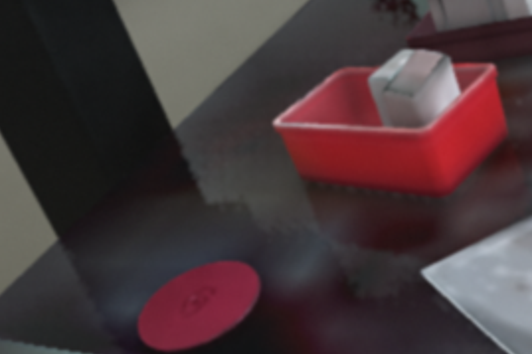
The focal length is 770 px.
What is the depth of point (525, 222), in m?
0.45
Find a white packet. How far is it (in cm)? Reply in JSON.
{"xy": [465, 10], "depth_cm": 67.5}
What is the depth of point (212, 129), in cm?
81.2
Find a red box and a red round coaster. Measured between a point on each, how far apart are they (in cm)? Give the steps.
Red box: pixel (465, 137), depth ≈ 52.1 cm
Red round coaster: pixel (226, 303), depth ≈ 50.7 cm
Gap in the image plane ≈ 19.7 cm
Depth gap = 52.1 − 50.7 = 1.4 cm
Distance = √(gap in the image plane² + depth gap²) = √(19.7² + 1.4²) = 19.7 cm
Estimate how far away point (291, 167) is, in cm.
65.5
